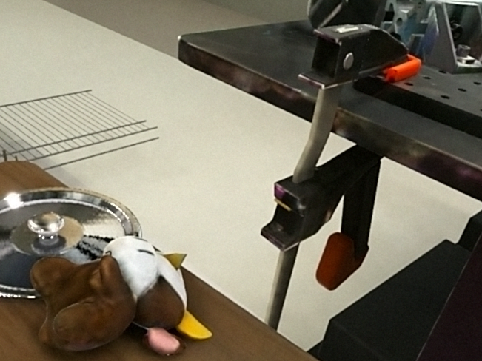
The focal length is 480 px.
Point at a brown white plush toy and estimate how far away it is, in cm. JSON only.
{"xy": [77, 290], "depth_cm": 19.3}
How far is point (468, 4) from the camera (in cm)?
35.1
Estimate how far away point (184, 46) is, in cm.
37.0
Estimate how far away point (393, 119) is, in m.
0.288
